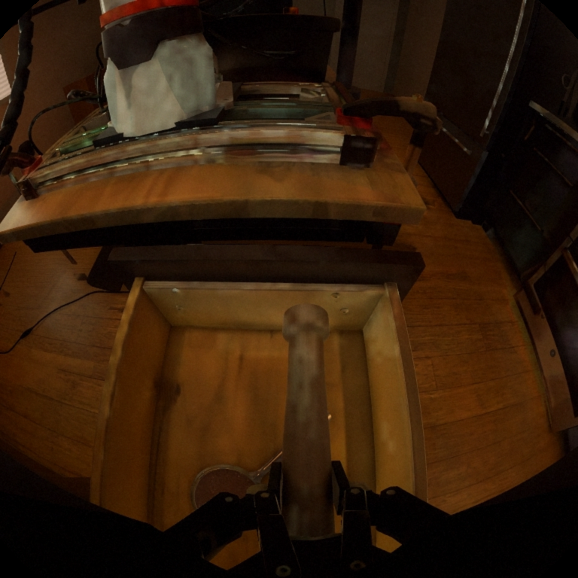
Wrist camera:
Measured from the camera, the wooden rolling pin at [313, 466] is 13.5 centimeters away.
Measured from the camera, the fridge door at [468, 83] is 93.6 centimeters away.
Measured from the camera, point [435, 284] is 111.3 centimeters away.
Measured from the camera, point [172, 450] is 22.4 centimeters away.
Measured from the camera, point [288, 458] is 14.2 centimeters away.
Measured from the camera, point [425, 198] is 151.1 centimeters away.
